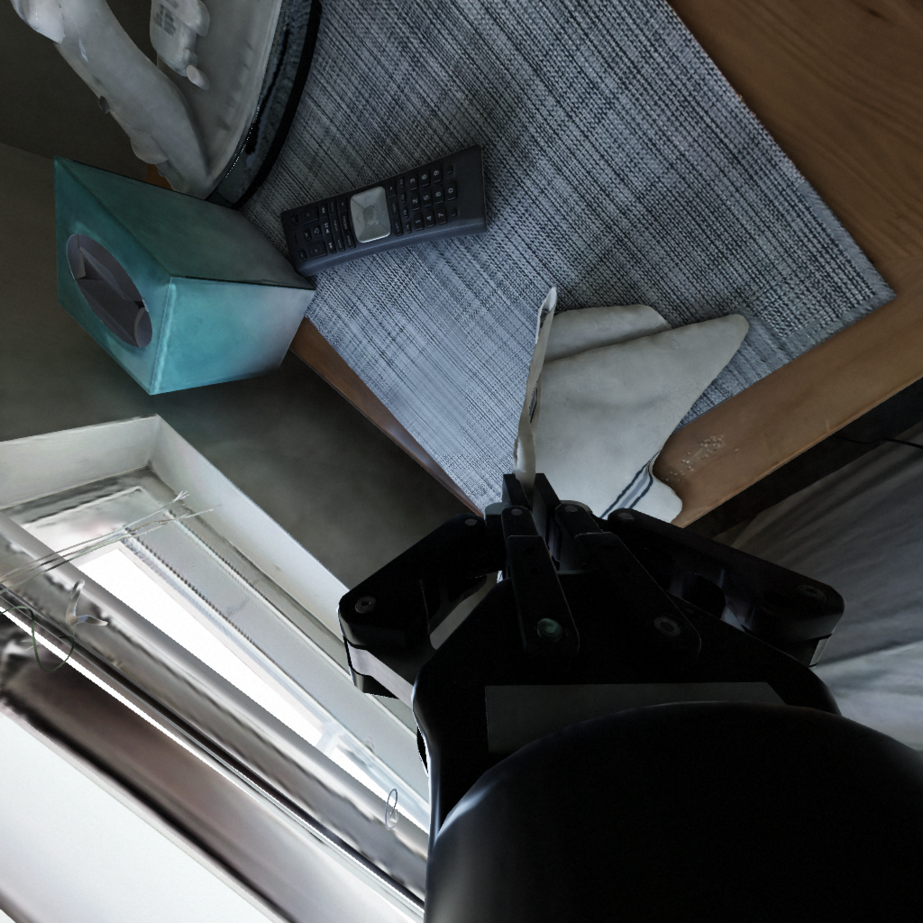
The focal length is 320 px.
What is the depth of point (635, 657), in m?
0.069
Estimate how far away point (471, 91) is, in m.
0.236
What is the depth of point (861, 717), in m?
0.309
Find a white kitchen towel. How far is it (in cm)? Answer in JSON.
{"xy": [567, 424], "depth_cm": 28.6}
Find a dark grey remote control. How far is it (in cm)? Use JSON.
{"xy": [349, 229], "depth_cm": 27.0}
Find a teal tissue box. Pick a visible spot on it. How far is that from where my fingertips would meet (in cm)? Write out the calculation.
Where the fingertips would meet: at (524, 491), depth ≈ 17.0 cm
Teal tissue box: at (220, 317), depth ≈ 26.5 cm
Ahead = object depth - fingertip depth = 26.5 - 17.0 = 9.5 cm
Right of the fingertips ≈ -22.9 cm
Down from the fingertips ≈ -13.3 cm
Total distance = √(ahead² + right² + down²) = √(9.5² + (-22.9)² + (-13.3)²) = 28.1 cm
